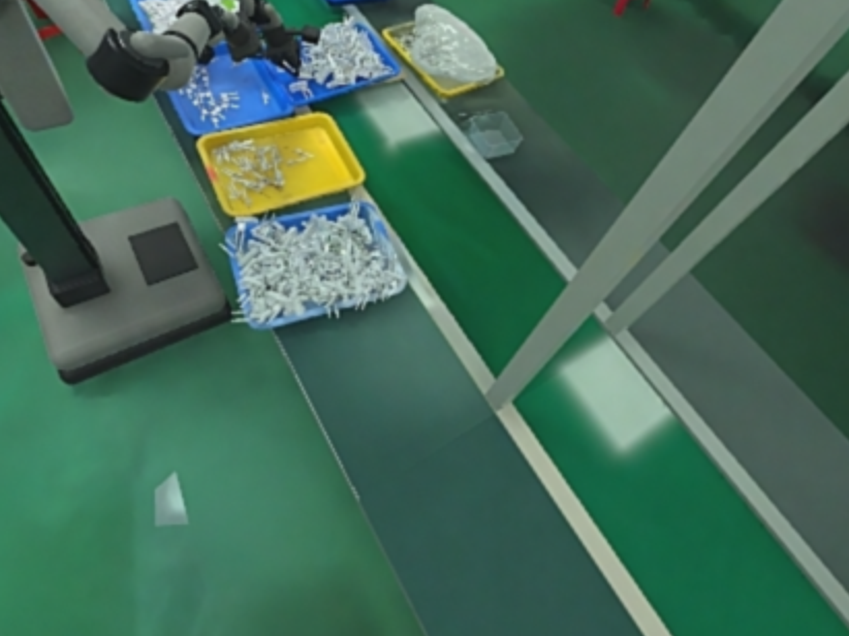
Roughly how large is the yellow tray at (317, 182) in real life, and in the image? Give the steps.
Real size ≈ 32.7 cm
Edge pixels: (211, 180), (347, 143)
Apparent size = √((347 − 211)² + (180 − 143)²) = 141 px
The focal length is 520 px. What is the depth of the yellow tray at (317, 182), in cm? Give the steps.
Depth = focal length × real size ÷ apparent size = 520 × 32.7 ÷ 141 = 120.6 cm
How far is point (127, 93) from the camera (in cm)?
73.2
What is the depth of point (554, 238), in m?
1.293
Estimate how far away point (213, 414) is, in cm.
159.1
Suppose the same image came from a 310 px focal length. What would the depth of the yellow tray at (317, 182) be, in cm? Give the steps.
Depth = focal length × real size ÷ apparent size = 310 × 32.7 ÷ 141 = 71.9 cm
